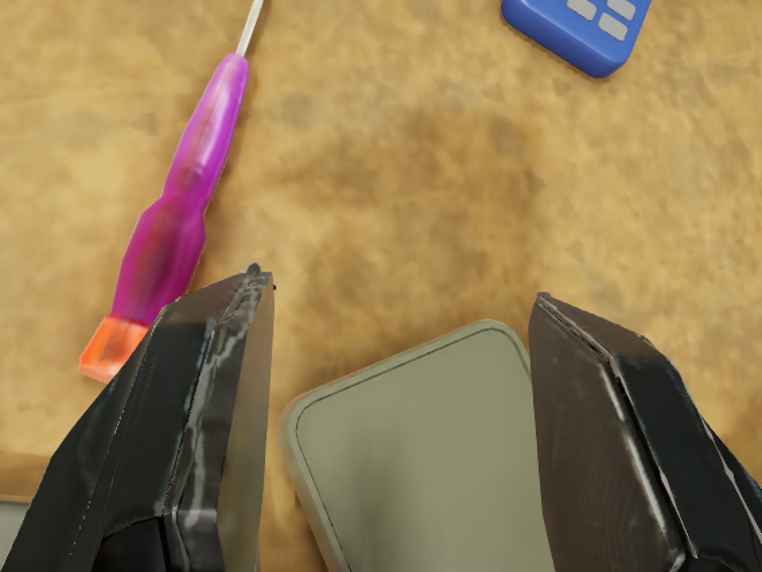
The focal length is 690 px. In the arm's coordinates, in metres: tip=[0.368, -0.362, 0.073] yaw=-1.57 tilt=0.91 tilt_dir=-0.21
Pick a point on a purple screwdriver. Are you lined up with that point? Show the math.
Purple screwdriver: at (159, 267)
Going straight down, the gripper lands at: (272, 374)
Error right in the image ≈ -0.036 m
Error up in the image ≈ 0.022 m
Image right, in the arm's axes = (cos(yaw), sin(yaw)) = (cos(-1.57), sin(-1.57)) = (0.001, -1.000)
Image up, in the arm's axes = (-sin(yaw), cos(yaw)) = (1.000, 0.001)
Move = error right × image right + error up × image up = -0.036 × (0.001, -1.000) + 0.022 × (1.000, 0.001) = (0.022, 0.036) m
Target = tip + move = (0.368, -0.362) + (0.022, 0.036) = (0.390, -0.326) m
Length of the move = √(0.022² + 0.036²) = 0.042 m
Lined up (within 0.02 m)? 0.042 ≥ 0.02, so no
